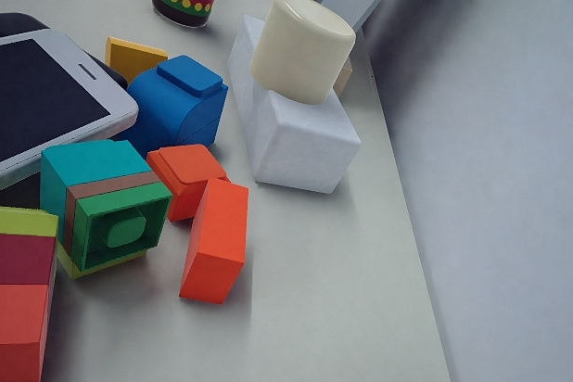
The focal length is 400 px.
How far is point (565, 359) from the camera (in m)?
0.179
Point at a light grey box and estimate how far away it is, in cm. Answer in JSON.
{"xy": [309, 156], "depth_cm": 24.9}
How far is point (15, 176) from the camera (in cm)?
14.8
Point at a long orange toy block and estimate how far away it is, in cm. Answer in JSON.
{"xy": [211, 247], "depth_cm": 15.9}
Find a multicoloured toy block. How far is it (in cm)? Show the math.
Location: (110, 183)
Endpoints: (85, 141), (125, 256)
Span in pixels = sqrt((125 - 85)**2 + (256 - 141)**2) = 122 px
Actual span ~ 4.7 cm
Distance = focal length * actual span / span in pixels = 400 * 4.7 / 122 = 15.4 cm
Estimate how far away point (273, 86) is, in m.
0.246
